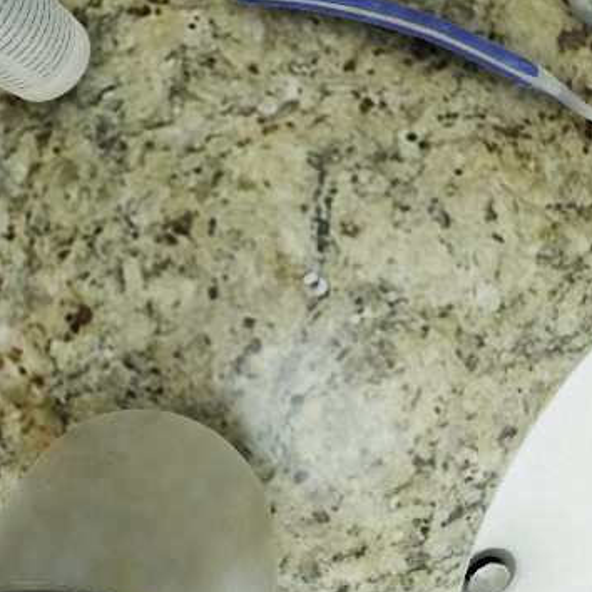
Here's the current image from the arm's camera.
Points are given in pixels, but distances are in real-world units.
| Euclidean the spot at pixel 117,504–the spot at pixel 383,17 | 6.5 in. |
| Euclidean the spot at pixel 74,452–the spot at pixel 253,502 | 2.0 in. |
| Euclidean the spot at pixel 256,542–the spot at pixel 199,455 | 1.1 in. |
